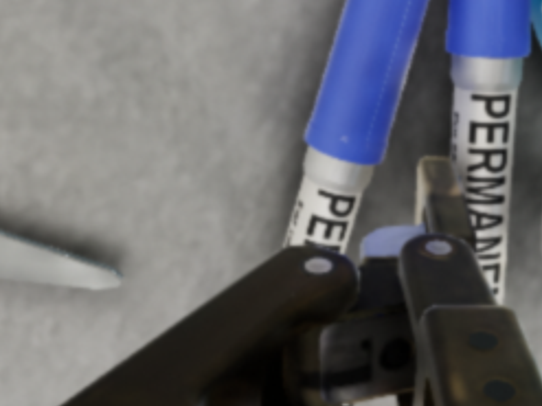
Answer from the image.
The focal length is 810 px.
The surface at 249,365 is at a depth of 10.4 centimeters.
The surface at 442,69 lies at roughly 17.0 centimeters from the camera.
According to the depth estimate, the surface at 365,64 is 15.4 centimeters from the camera.
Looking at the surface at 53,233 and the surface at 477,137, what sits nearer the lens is the surface at 477,137.
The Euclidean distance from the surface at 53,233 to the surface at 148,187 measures 2.4 centimeters.
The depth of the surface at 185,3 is 17.0 centimeters.
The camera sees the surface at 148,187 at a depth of 18.5 centimeters.
